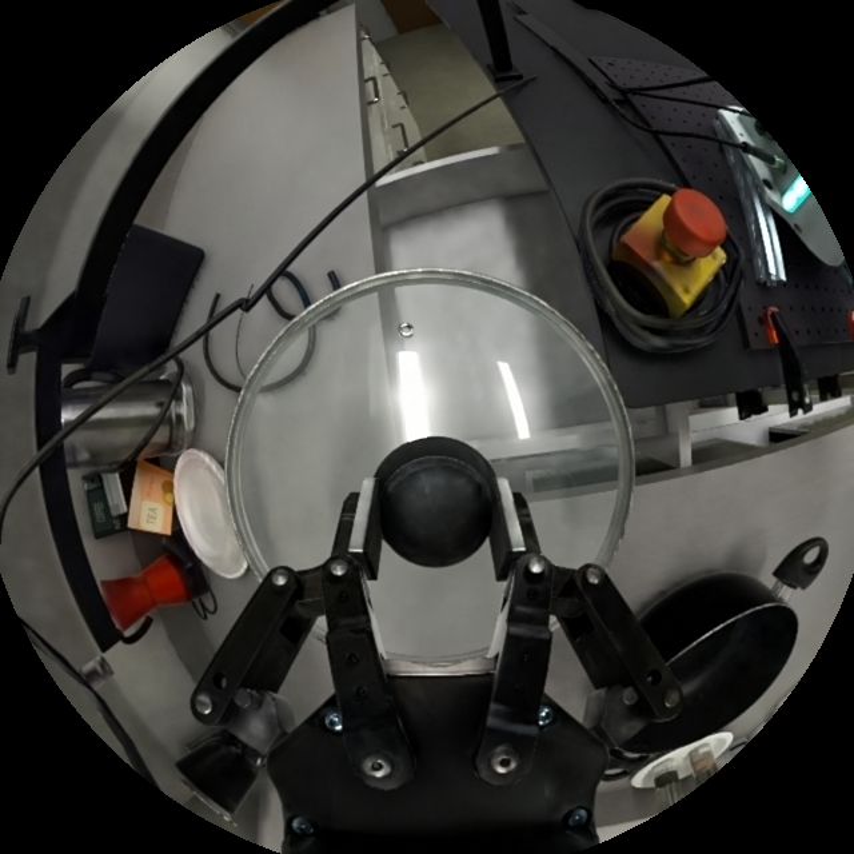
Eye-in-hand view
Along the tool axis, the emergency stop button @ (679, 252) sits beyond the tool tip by 0.10 m.
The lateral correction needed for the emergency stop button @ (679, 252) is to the right.
